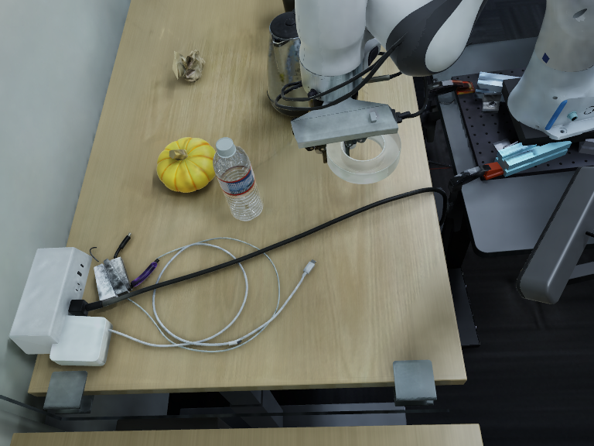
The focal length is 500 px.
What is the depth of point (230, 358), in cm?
80.4
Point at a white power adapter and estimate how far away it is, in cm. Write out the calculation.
Position in the image: (84, 349)
Edge pixels: (59, 340), (109, 342)
Size in the image = √((109 - 59)² + (342 - 340)²) = 50 px
Actual size ≈ 7.8 cm
Distance = focal length · actual size / size in the image = 500 · 7.8 / 50 = 78.0 cm
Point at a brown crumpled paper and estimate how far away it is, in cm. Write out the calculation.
Position in the image: (194, 60)
Edge pixels: (188, 55), (188, 81)
Size in the image = 81 - 55 = 26 px
Actual size ≈ 5.9 cm
Distance = focal length · actual size / size in the image = 500 · 5.9 / 26 = 113.5 cm
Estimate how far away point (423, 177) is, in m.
0.95
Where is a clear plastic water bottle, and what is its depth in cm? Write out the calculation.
Position in the image: (248, 198)
Edge pixels: (222, 189), (255, 178)
Size in the image = √((255 - 222)² + (189 - 178)²) = 35 px
Actual size ≈ 6.0 cm
Distance = focal length · actual size / size in the image = 500 · 6.0 / 35 = 85.7 cm
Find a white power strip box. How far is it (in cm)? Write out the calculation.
Position in the image: (33, 336)
Edge pixels: (33, 353), (68, 247)
Size in the image = √((68 - 33)² + (353 - 247)²) = 112 px
Actual size ≈ 18.5 cm
Distance = focal length · actual size / size in the image = 500 · 18.5 / 112 = 82.6 cm
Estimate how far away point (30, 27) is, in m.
0.97
